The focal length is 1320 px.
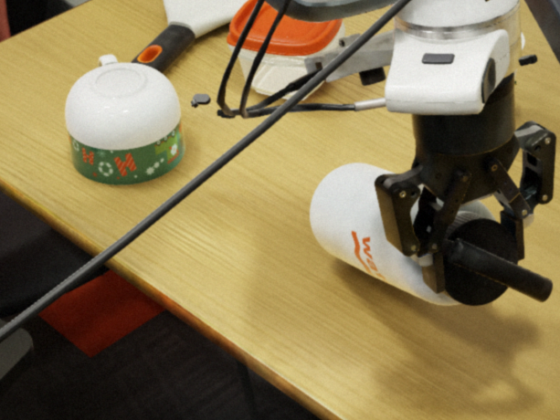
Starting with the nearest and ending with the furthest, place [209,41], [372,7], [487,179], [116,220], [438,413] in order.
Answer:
[372,7], [487,179], [438,413], [116,220], [209,41]

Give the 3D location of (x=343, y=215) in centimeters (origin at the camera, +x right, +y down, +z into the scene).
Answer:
(5.4, 0.4, 113.7)

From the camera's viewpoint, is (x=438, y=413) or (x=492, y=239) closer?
(x=492, y=239)

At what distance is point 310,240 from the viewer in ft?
4.127

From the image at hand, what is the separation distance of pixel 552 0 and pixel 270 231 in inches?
28.62

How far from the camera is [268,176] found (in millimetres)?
1341

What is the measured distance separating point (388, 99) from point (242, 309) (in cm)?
37.4

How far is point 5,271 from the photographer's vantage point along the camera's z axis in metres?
1.643

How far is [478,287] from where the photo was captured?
3.299 feet

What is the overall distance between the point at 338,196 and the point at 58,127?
402 millimetres

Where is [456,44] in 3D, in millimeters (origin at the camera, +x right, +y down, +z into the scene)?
(117, -110, 876)

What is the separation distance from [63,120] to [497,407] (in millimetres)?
605

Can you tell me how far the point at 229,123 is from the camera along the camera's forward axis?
141.8 cm

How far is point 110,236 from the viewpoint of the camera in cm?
127.4

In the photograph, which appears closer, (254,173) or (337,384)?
(337,384)

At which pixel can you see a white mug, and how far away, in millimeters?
(129, 120), 1298 millimeters

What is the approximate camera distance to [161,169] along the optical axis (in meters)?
1.341

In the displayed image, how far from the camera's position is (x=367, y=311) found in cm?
117.6
